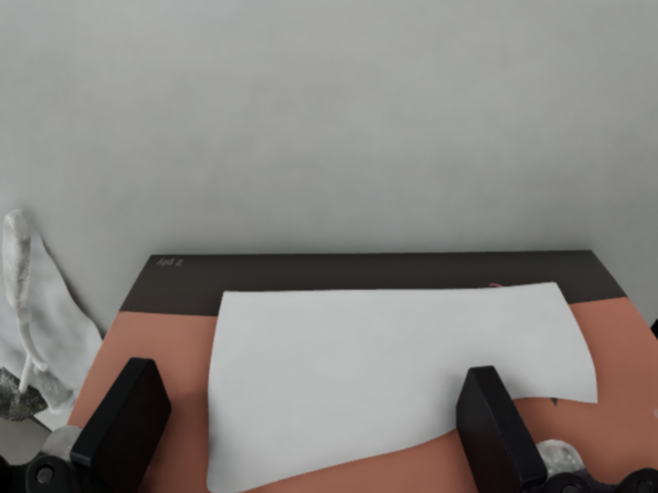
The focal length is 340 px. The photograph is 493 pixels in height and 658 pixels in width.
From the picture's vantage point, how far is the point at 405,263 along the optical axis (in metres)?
0.143

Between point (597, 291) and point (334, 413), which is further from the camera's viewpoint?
point (597, 291)

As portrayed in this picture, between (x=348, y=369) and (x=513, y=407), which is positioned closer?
(x=513, y=407)

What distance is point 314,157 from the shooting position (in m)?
0.124

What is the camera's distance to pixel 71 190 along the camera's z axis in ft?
0.419

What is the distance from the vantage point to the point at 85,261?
0.505ft

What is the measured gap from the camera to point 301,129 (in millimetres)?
117

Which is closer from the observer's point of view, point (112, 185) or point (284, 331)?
point (284, 331)

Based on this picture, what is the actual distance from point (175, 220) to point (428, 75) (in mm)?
119

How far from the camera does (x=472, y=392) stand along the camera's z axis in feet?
0.248

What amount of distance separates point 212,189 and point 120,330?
0.222 ft

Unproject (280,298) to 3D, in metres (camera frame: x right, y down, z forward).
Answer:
(-0.015, 0.016, 0.105)

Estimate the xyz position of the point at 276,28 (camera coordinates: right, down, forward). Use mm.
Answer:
(-18, -72, 95)

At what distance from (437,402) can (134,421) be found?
81 millimetres

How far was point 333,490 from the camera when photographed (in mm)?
71

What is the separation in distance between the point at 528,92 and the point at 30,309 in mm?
329

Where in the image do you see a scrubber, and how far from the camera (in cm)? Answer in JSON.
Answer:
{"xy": [19, 232], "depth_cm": 12.4}

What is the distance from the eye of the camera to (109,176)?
0.410ft
